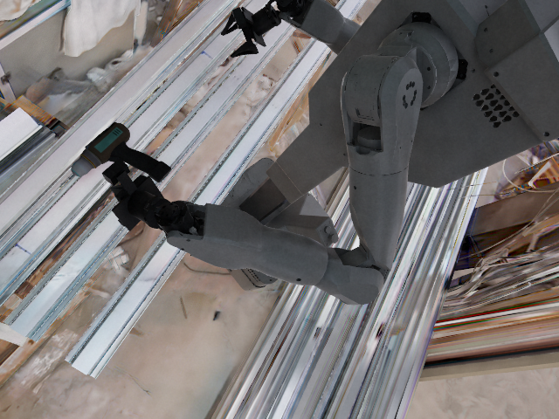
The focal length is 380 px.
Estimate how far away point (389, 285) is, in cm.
192.8
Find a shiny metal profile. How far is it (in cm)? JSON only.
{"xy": [293, 378], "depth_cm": 175.6}
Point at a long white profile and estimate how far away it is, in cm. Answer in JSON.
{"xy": [25, 248], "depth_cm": 88.9}
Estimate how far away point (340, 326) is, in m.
1.841
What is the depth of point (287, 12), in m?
1.008
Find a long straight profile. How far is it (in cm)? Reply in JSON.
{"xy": [133, 299], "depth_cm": 93.7}
